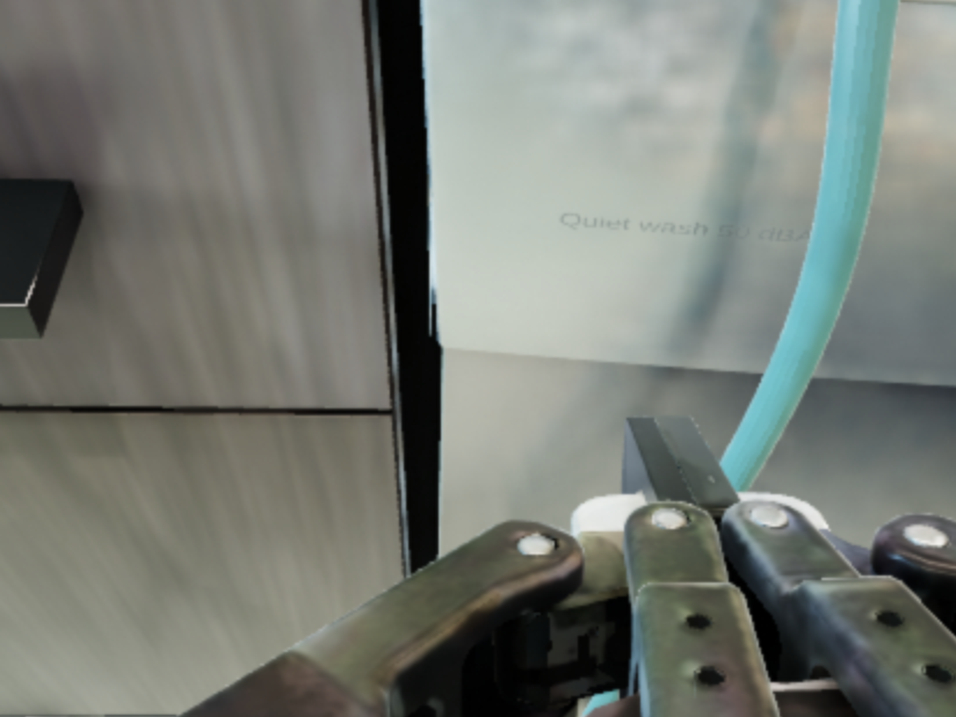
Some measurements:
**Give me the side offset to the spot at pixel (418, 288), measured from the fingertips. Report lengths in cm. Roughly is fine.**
The side-to-side move that centers the gripper on the spot at pixel (418, 288) is 5 cm left.

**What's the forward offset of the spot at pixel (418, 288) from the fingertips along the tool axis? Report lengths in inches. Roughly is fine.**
The along-axis distance from the fingertips to the spot at pixel (418, 288) works out to 6 in.

